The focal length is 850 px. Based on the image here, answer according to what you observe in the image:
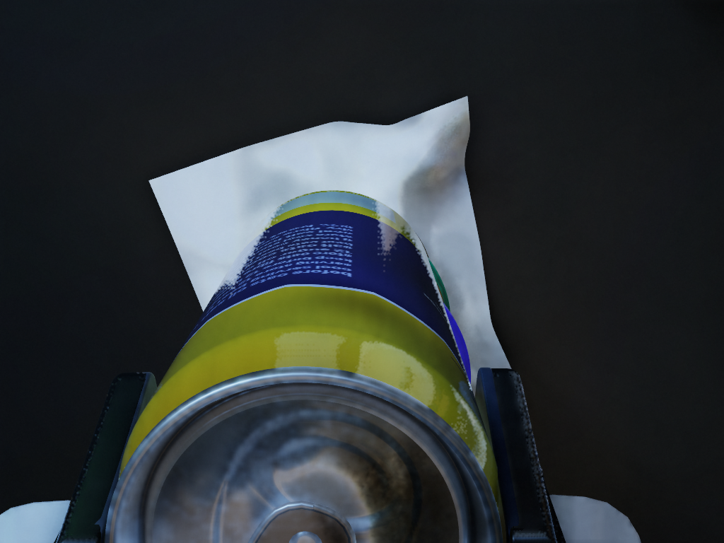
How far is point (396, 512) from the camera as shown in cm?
11.9

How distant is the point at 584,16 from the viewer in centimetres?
39.5

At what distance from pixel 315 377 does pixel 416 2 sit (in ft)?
1.04

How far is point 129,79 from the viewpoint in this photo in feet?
1.31

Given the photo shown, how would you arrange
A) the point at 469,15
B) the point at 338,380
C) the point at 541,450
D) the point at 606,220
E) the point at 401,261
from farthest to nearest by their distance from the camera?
the point at 541,450 > the point at 606,220 > the point at 469,15 > the point at 401,261 > the point at 338,380

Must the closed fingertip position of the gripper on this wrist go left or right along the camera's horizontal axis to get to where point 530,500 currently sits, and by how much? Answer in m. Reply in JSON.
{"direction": "right", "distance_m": 0.032}

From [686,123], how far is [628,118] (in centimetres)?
2.8

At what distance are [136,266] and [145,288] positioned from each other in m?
0.01

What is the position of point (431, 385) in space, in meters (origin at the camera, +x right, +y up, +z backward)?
(0.010, -0.016, -0.119)

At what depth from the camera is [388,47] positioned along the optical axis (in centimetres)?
39.7

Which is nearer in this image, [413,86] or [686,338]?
[413,86]

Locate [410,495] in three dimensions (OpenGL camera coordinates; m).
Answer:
(0.007, -0.031, -0.118)

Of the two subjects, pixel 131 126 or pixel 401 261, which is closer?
pixel 401 261

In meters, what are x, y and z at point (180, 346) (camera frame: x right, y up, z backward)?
(-0.092, -0.038, -0.433)

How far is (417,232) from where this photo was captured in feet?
1.37

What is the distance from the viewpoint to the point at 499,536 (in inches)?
4.51

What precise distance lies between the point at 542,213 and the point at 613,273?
48mm

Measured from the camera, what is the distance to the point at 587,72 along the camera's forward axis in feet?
1.32

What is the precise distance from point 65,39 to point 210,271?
126 millimetres

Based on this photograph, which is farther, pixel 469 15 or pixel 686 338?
pixel 686 338

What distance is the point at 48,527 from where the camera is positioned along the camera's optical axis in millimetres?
123

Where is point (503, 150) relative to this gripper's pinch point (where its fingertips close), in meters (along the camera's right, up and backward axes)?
(0.076, 0.080, -0.254)

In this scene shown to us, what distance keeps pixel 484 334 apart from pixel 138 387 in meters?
0.30

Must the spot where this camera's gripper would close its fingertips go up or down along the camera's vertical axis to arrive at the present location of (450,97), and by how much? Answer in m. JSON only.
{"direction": "up", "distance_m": 0.104}

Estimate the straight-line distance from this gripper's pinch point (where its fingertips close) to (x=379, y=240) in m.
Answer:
0.05

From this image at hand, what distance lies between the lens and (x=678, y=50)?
0.40 m

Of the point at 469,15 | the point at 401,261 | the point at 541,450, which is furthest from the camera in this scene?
the point at 541,450
